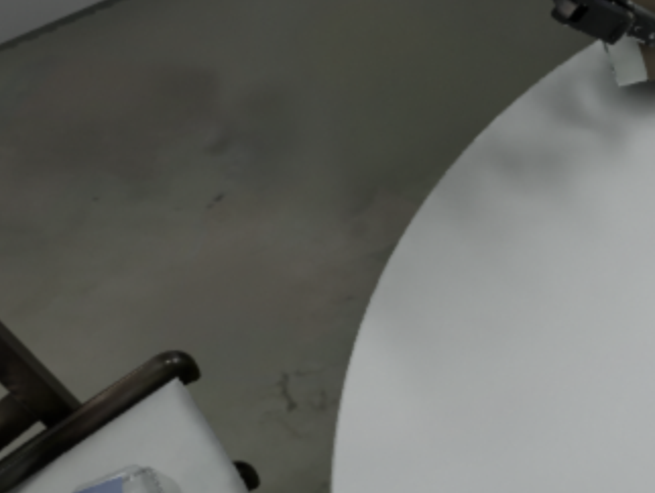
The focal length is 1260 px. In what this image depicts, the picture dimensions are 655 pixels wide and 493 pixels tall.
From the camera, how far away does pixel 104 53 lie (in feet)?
8.371

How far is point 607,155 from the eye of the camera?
3.000 ft

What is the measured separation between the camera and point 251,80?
236.7 cm

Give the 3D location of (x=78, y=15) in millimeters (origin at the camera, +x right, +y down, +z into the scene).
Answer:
(-521, -484, 2677)

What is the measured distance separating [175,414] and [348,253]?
95.8 centimetres

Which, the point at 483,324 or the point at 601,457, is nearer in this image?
the point at 601,457

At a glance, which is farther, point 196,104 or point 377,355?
point 196,104

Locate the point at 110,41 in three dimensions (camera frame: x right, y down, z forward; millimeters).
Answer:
(-436, -413, 2577)

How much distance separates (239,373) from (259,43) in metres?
0.805

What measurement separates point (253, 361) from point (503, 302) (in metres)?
1.075

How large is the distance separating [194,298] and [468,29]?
732 millimetres

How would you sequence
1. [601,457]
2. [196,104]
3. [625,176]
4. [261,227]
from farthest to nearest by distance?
[196,104] > [261,227] > [625,176] > [601,457]

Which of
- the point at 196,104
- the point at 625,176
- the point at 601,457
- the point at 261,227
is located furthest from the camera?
the point at 196,104

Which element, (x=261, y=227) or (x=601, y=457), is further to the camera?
(x=261, y=227)

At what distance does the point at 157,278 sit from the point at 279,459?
0.444 m

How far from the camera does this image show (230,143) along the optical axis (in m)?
2.253

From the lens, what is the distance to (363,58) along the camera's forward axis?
232.7 centimetres

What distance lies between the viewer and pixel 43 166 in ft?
7.701

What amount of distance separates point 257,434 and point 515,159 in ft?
3.106

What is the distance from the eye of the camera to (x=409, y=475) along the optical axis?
77.3 centimetres

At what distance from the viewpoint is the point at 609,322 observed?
0.810 m

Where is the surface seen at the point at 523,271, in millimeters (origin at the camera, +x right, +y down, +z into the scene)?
(134, 18, 859)

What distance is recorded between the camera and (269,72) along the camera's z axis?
2.370 metres
